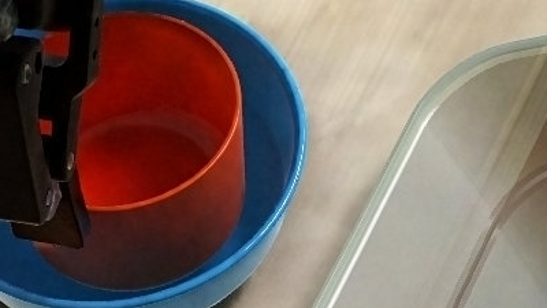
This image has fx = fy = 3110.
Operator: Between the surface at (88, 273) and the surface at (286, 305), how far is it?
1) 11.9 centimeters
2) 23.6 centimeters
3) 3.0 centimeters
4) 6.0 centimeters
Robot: 4)
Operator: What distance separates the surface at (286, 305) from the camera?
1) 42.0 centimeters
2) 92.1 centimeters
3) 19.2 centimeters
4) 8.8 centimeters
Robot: 2)
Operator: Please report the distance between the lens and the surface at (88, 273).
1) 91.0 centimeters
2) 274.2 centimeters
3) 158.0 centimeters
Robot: 1)
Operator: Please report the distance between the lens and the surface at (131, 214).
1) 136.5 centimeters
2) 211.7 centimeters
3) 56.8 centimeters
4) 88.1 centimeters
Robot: 4)
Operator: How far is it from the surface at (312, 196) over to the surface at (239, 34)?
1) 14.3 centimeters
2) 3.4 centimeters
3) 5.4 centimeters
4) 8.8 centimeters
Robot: 3)
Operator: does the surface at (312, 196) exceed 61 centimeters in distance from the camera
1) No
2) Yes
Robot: 2)
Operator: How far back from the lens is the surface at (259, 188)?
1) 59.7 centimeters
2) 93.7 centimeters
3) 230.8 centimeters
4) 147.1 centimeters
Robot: 2)
